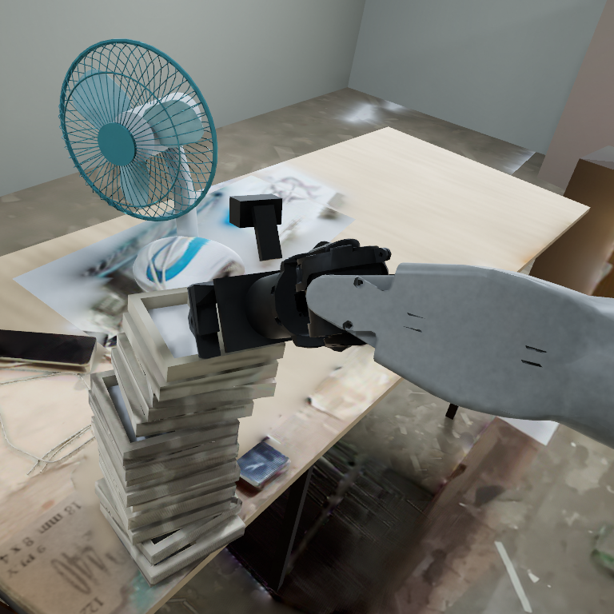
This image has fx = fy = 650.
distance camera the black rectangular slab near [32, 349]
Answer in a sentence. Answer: It's about 0.93 m away.
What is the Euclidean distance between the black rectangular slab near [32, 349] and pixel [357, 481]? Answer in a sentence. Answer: The distance is about 1.32 m.
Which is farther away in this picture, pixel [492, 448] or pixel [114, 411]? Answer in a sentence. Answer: That's pixel [492, 448].
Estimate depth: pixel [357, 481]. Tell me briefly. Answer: 2.02 m.
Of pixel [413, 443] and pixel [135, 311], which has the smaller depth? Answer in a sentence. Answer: The nearer one is pixel [135, 311].
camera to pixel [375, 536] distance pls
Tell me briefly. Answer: Somewhere near 1.86 m.
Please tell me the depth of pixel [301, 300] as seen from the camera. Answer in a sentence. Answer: Its depth is about 0.60 m.
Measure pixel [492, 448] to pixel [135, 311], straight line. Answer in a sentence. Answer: It's about 1.86 m.
